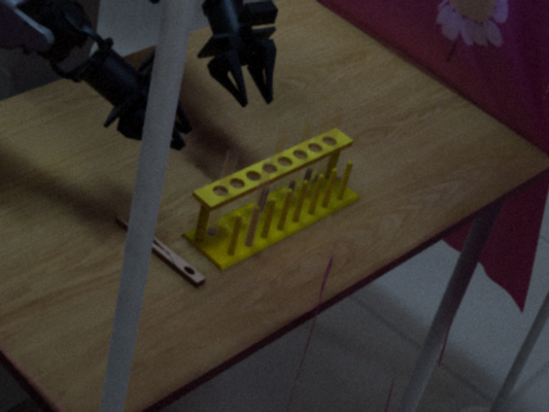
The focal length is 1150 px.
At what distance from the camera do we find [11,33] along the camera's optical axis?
147.4 centimetres

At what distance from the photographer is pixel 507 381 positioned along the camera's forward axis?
2.35 metres

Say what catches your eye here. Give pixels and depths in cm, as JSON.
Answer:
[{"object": "clear test tube", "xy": [262, 192], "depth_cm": 158.3}, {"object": "wooden test tube holder", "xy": [159, 248], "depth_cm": 160.4}]

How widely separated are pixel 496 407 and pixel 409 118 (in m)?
0.73

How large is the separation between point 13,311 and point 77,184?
10.75 inches

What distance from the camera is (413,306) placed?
2.73 meters

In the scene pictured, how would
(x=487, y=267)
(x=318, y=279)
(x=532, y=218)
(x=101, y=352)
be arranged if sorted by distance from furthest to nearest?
(x=487, y=267) > (x=532, y=218) > (x=318, y=279) > (x=101, y=352)

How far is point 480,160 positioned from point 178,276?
62.3 centimetres

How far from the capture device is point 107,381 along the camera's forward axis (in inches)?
40.64

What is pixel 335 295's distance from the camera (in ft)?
5.32

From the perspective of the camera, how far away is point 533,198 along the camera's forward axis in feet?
6.80

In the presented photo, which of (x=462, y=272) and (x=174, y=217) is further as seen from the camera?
(x=462, y=272)

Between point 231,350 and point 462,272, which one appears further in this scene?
point 462,272

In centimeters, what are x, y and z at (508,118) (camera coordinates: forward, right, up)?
(202.1, 41.2, 15.3)

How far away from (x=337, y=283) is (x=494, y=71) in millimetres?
556

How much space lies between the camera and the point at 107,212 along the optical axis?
1.66 m

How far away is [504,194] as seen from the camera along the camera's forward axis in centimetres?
188.2

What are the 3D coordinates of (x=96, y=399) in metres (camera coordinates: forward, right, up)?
(1.398, -0.216, -0.234)
